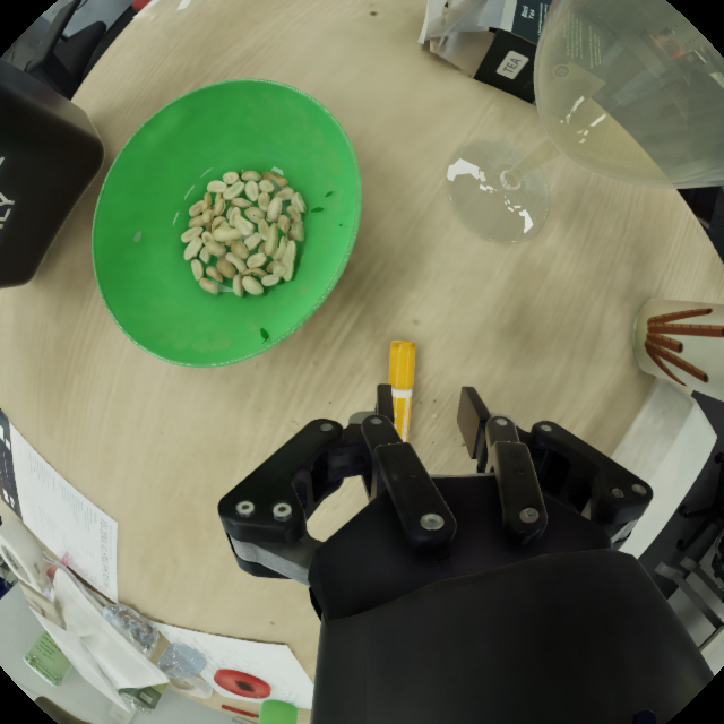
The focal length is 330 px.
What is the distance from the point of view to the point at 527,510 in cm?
6.9

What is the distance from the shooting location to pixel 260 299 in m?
0.198

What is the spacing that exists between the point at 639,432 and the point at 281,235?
1.063 feet

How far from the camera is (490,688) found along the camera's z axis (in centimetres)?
2.0

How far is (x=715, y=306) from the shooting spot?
12.6cm

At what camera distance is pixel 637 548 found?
0.181 meters

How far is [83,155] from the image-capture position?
0.147 metres

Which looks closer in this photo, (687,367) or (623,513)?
(623,513)

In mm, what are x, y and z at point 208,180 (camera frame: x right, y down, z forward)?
(-105, -124, 182)

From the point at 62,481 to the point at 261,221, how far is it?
0.367m

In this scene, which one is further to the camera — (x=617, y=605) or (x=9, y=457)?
(x=9, y=457)

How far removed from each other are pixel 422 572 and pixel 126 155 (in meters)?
0.234

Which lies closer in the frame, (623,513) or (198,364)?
(623,513)

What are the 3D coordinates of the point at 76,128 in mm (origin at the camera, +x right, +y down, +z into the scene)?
(-215, -176, 130)

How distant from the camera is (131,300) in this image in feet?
0.518

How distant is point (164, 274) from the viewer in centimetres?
18.4

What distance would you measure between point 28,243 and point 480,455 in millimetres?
359

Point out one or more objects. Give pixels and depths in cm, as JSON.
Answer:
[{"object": "green bowl", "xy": [129, 291], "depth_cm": 15.8}, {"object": "peanut", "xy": [257, 289], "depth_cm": 19.2}]
